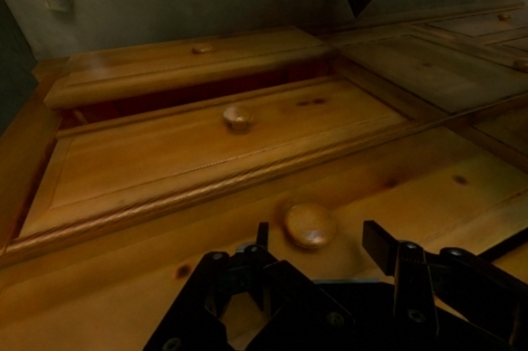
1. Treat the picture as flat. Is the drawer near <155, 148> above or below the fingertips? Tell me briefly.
In the picture, the drawer near <155, 148> is above the fingertips.
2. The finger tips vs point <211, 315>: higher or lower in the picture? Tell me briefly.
In the picture, the finger tips appear higher than point <211, 315>.
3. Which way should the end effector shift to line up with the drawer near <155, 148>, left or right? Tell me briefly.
Should be left.
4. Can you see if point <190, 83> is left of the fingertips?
yes
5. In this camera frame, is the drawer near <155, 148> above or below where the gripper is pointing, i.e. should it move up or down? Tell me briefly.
Nudge it up.
